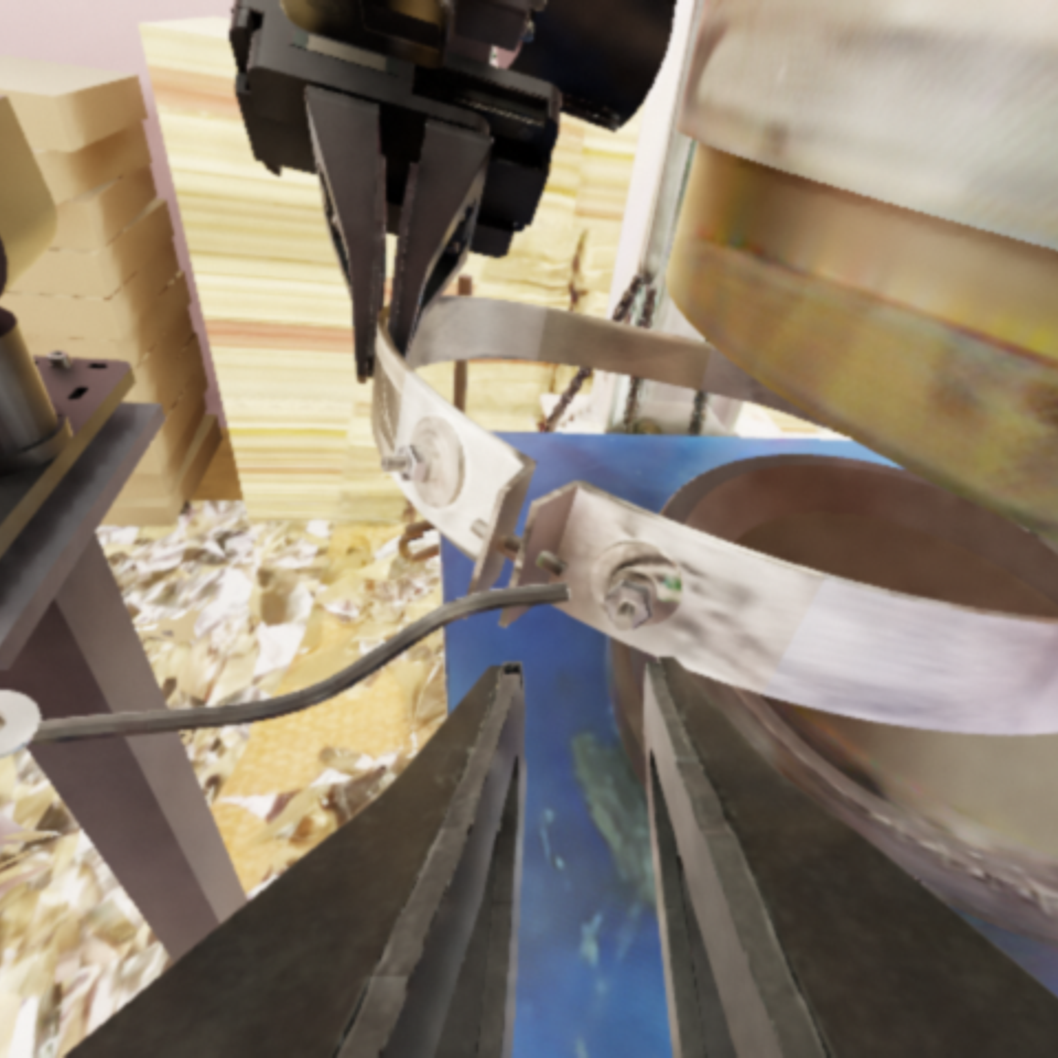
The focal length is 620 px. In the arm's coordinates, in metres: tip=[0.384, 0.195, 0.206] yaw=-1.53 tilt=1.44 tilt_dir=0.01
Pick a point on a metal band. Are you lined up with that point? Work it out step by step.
Metal band: at (693, 591)
Going straight down, the gripper lands at: (507, 1000)
Offset right in the picture ≈ 0.024 m
Offset up in the picture ≈ 0.030 m
Picture right, in the arm's axes = (cos(yaw), sin(yaw)) = (cos(-1.53), sin(-1.53)) = (0.041, -0.999)
Picture up, in the arm's axes = (-sin(yaw), cos(yaw)) = (0.999, 0.041)
Move = offset right × picture right + offset up × picture up = 0.024 × (0.041, -0.999) + 0.030 × (0.999, 0.041) = (0.031, -0.023) m
Goal = tip + move = (0.384, 0.195) + (0.031, -0.023) = (0.415, 0.172) m
Distance to move = √(0.031² + (-0.023)²) = 0.039 m
Lined up (within 0.02 m)? 0.039 ≥ 0.02, so no
